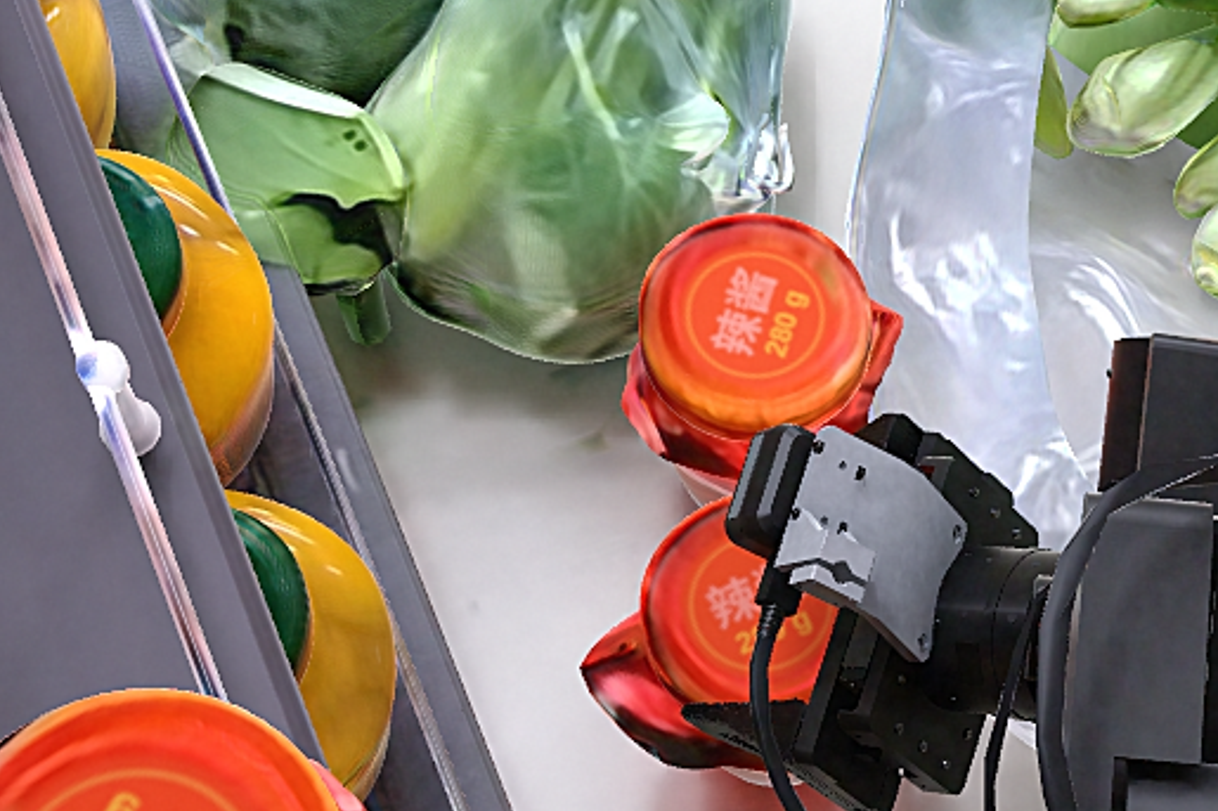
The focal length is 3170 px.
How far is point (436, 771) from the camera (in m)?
1.141
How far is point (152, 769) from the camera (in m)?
0.617
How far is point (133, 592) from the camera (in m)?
0.773
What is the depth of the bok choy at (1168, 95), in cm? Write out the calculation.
Real size ≈ 3.7 cm
Opposite edges: (1151, 45), (1180, 131)
Size in pixels = √((1180 - 1151)² + (131 - 45)²) = 91 px
Distance = focal length · real size / size in pixels = 3170 · 3.7 / 91 = 128.9 cm
